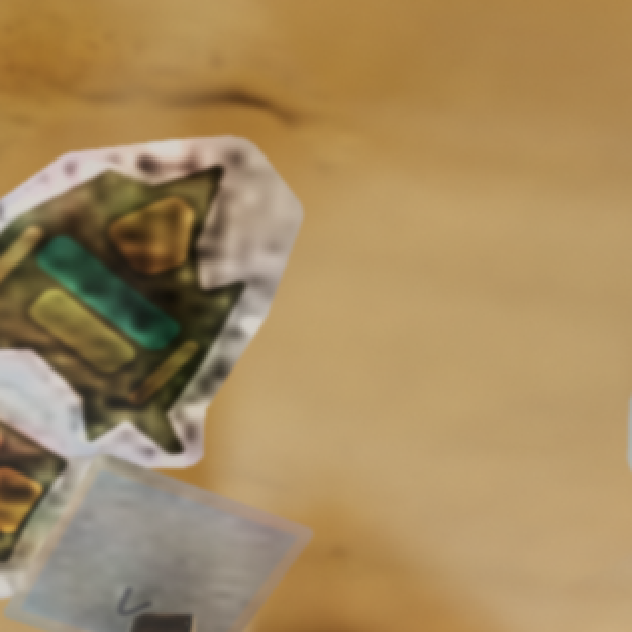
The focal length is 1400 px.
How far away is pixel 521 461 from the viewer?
0.470 feet

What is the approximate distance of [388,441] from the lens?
0.141 metres

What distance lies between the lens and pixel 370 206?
0.123 metres

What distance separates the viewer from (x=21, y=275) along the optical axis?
0.419 feet

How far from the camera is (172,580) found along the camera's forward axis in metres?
0.156

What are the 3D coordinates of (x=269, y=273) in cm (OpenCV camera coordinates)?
(-0.4, -0.4, 12.8)

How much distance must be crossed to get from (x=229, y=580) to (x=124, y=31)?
6.8cm

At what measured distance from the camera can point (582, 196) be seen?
0.402 feet

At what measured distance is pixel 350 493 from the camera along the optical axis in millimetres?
146

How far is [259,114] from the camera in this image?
0.384 ft

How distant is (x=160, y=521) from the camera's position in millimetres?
149

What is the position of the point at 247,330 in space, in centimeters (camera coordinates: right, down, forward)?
(-0.6, 0.1, 13.2)

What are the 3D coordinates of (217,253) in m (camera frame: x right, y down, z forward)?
(-0.009, -0.005, 0.126)

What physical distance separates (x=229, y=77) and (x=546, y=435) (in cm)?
5.0
